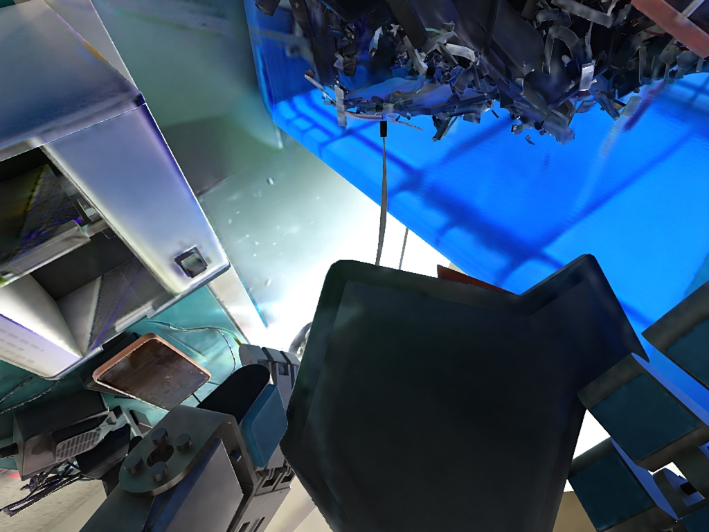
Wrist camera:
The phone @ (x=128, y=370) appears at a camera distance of 0.409 m.
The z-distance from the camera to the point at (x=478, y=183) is 0.288 m.
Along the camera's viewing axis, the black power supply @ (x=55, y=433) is 0.377 m out.
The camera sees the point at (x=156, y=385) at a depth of 0.457 m.
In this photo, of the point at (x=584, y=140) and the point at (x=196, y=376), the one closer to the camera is the point at (x=584, y=140).
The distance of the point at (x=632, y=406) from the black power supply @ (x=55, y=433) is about 0.514 m.
